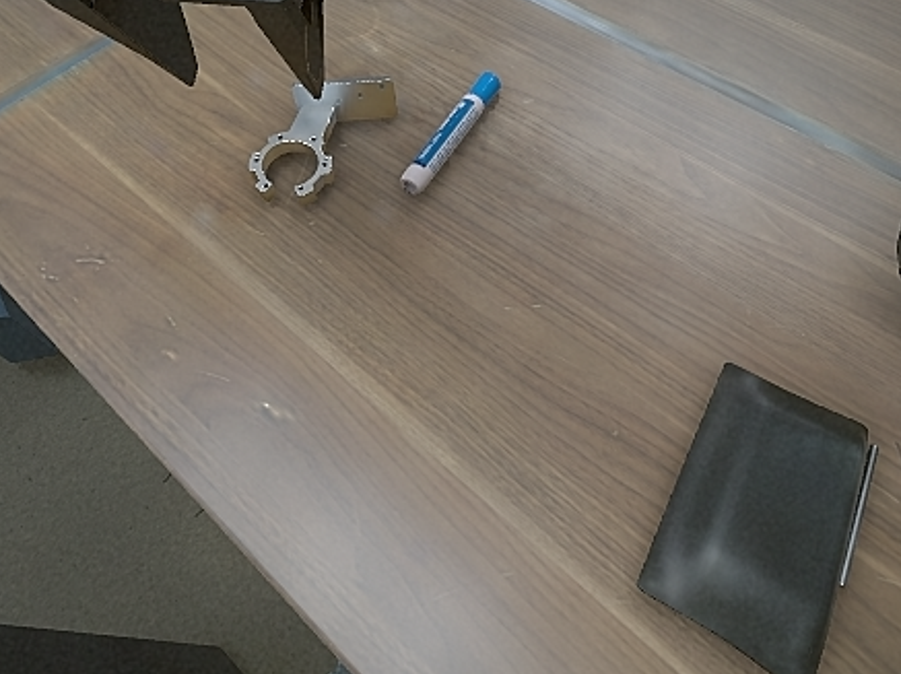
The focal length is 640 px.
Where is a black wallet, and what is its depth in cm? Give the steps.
Position in the image: (788, 547)
Edge pixels: (723, 638), (815, 404)
Size in pixels = √((815 - 723)² + (638 - 404)²) = 251 px
Actual size ≈ 13.5 cm
Distance from the camera = focal length × actual size / size in pixels = 640 × 13.5 / 251 = 34.4 cm
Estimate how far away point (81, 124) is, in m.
0.508
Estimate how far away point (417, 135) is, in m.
0.484
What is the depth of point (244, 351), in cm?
40.6
